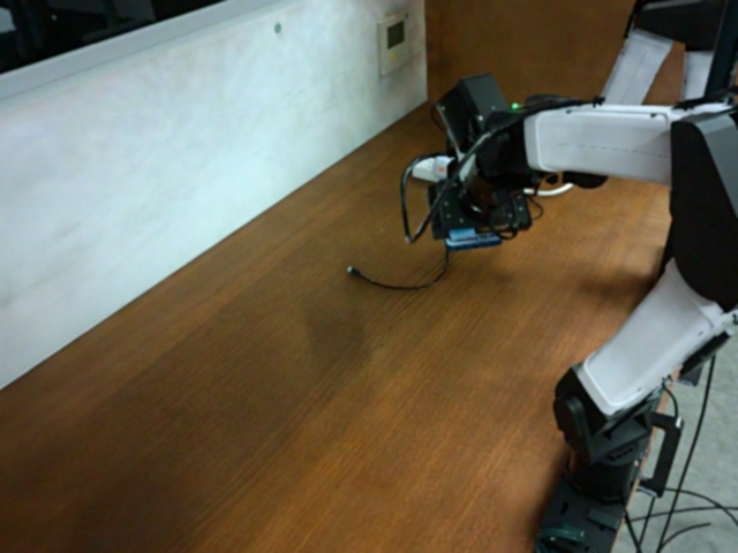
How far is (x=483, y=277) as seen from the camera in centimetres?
112.5

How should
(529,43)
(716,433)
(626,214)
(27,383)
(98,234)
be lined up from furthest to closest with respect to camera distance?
1. (716,433)
2. (529,43)
3. (626,214)
4. (98,234)
5. (27,383)

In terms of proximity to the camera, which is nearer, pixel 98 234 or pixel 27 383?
pixel 27 383

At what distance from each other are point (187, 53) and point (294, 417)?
0.61 meters

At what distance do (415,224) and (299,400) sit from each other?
0.49m

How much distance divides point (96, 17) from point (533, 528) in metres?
0.91

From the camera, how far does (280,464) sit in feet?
2.69

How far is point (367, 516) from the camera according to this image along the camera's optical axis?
75.4 cm

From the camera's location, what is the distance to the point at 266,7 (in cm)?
125.5

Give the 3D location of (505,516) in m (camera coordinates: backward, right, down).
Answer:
(-0.745, 0.151, 0.265)

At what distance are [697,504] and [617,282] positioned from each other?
822 mm

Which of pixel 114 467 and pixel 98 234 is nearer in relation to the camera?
pixel 114 467

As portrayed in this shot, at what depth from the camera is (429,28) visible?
1702mm

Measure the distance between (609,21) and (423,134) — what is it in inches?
18.53

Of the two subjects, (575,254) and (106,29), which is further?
(575,254)

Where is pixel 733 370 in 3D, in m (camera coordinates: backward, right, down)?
(-1.961, 1.060, 0.273)

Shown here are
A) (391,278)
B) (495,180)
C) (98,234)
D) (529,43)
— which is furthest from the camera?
(529,43)

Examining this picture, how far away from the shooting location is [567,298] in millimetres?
1064

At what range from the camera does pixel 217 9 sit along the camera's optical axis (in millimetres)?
1166

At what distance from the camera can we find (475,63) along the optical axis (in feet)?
5.51

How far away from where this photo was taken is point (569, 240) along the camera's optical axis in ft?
3.96

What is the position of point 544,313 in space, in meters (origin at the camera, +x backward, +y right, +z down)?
(-1.036, 0.270, 0.057)

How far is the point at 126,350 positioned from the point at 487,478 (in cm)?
56.4
